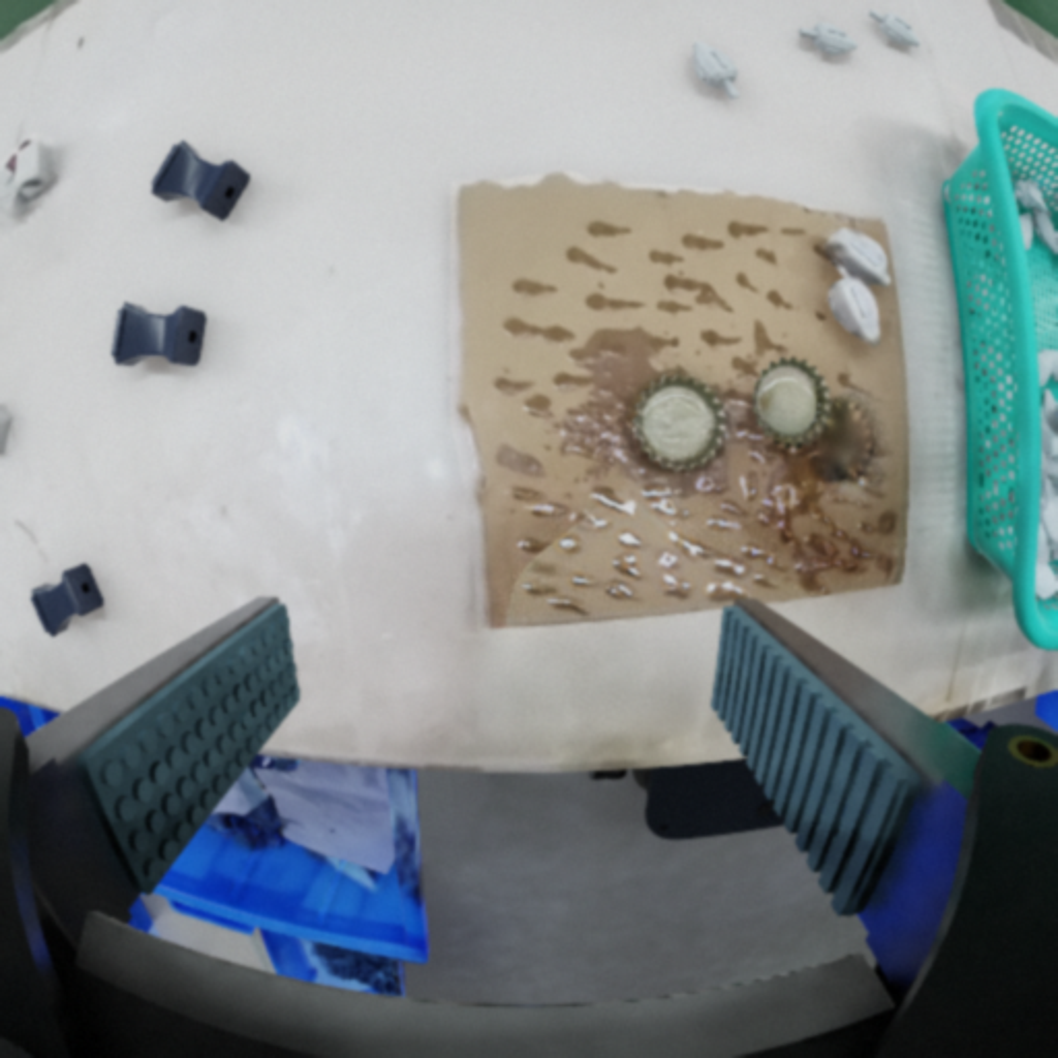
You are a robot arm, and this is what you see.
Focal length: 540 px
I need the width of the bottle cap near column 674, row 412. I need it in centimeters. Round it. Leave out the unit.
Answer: 3
